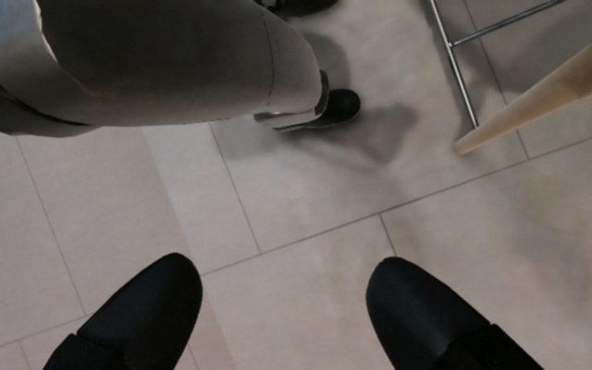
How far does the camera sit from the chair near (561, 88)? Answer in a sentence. From where the picture was taken, the chair near (561, 88) is about 312 mm away.
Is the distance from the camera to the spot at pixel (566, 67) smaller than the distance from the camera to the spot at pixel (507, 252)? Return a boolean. True
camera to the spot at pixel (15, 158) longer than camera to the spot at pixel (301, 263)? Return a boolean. True
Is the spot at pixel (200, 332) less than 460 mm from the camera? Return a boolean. False
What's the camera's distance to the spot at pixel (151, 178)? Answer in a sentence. From the viewpoint of this photo, the spot at pixel (151, 178) is 1007 mm away.
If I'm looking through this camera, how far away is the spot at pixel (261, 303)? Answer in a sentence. In this image, the depth of the spot at pixel (261, 303) is roughly 949 mm.
